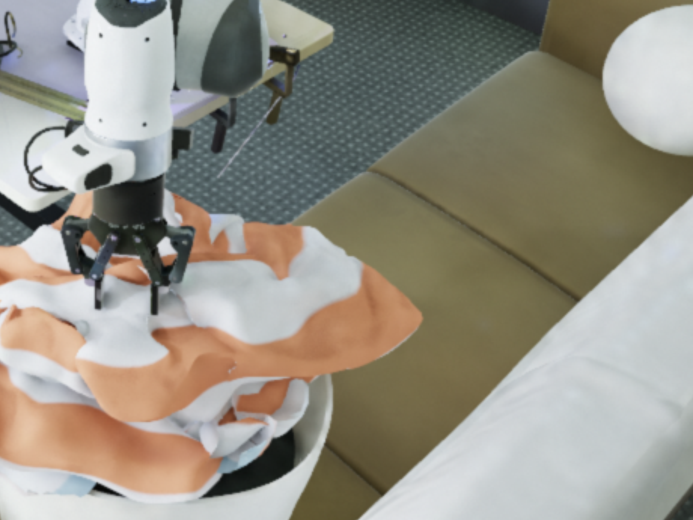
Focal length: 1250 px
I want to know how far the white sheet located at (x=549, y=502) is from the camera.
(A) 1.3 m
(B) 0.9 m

(A) 1.3 m

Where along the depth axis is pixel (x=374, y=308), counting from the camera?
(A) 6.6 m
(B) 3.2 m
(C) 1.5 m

(C) 1.5 m

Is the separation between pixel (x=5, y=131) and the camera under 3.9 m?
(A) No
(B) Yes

(B) Yes

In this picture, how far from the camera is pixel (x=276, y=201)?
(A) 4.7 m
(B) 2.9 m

(B) 2.9 m

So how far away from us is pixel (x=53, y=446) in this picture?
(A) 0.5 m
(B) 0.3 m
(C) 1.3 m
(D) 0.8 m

(C) 1.3 m

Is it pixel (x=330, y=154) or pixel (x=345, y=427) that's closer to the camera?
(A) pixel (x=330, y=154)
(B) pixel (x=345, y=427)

(B) pixel (x=345, y=427)

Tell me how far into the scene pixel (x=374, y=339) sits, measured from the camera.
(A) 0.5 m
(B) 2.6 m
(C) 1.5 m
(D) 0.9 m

(C) 1.5 m

